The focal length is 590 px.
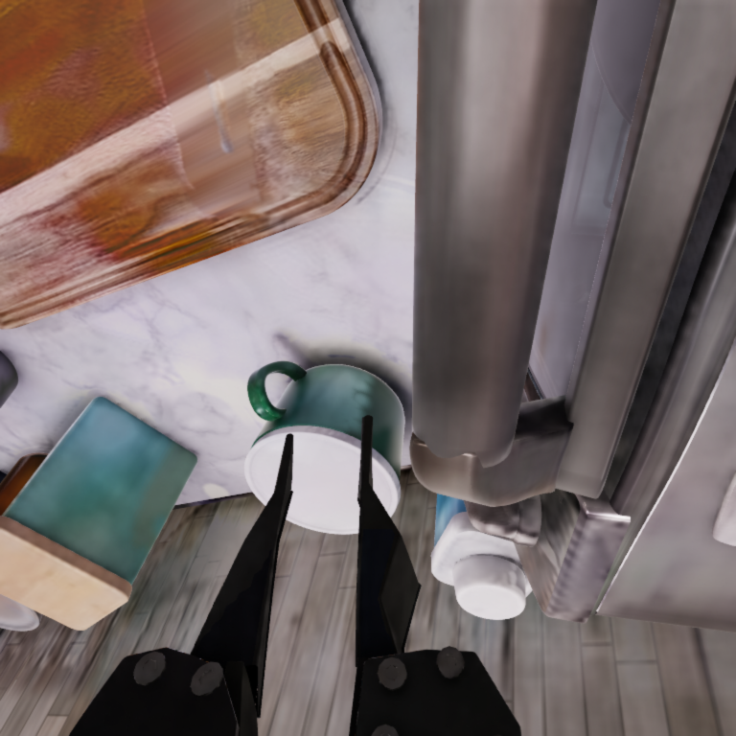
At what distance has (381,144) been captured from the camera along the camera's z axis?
33.9 cm

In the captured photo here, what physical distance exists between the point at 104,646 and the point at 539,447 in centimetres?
51.2

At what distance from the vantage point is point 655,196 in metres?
0.128

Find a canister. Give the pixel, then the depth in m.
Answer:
(87, 493), 0.484 m

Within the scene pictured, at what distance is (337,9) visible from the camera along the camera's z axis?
28.4 centimetres

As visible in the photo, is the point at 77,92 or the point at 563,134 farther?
the point at 77,92

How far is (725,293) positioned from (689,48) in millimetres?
56

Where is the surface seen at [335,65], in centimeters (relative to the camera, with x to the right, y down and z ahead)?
(-1.6, -15.4, 30.3)

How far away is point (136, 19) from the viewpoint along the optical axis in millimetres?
303

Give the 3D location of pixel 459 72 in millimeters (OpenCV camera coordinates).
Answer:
(16, -50, 101)

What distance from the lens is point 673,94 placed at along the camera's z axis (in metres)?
0.115

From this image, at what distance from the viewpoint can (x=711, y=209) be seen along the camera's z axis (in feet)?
0.446

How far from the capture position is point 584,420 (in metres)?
0.174

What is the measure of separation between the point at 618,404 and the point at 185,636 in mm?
453

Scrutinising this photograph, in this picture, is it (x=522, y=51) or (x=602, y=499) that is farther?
(x=602, y=499)

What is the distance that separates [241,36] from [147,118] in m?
0.076

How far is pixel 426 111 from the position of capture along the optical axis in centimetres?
10.8
